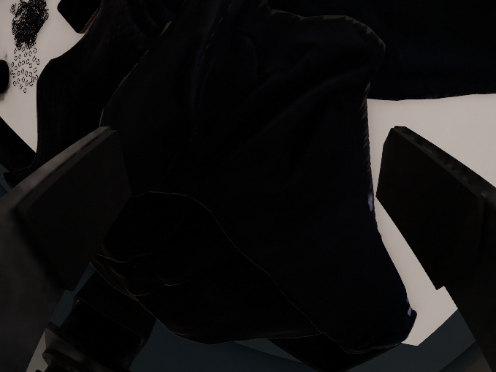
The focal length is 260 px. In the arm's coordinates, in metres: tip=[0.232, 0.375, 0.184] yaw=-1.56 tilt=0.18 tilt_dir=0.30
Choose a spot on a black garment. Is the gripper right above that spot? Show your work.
Black garment: pixel (245, 71)
Spot straight below the gripper: (261, 112)
Offset right in the picture ≈ -0.012 m
Offset up in the picture ≈ 0.033 m
Picture right, in the arm's axes = (cos(yaw), sin(yaw)) = (cos(-1.56), sin(-1.56)) = (0.011, -1.000)
Picture up, in the arm's axes = (-sin(yaw), cos(yaw)) = (1.000, 0.011)
Move = offset right × picture right + offset up × picture up = -0.012 × (0.011, -1.000) + 0.033 × (1.000, 0.011) = (0.033, 0.012) m
New position = tip + move = (0.232, 0.375) + (0.033, 0.012) = (0.265, 0.387) m
Length of the move = √(0.033² + 0.012²) = 0.035 m
Lined up (within 0.02 m)? 0.035 ≥ 0.02, so no
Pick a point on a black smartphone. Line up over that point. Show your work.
Black smartphone: pixel (87, 0)
Spot straight below the gripper: (261, 112)
Offset right in the picture ≈ -0.225 m
Offset up in the picture ≈ 0.150 m
Picture right, in the arm's axes = (cos(yaw), sin(yaw)) = (cos(-1.56), sin(-1.56)) = (0.011, -1.000)
Picture up, in the arm's axes = (-sin(yaw), cos(yaw)) = (1.000, 0.011)
Move = offset right × picture right + offset up × picture up = -0.225 × (0.011, -1.000) + 0.150 × (1.000, 0.011) = (0.148, 0.227) m
New position = tip + move = (0.232, 0.375) + (0.148, 0.227) = (0.380, 0.602) m
Length of the move = √(0.148² + 0.227²) = 0.271 m
Lined up to begin with (within 0.02 m)? 0.271 ≥ 0.02, so no
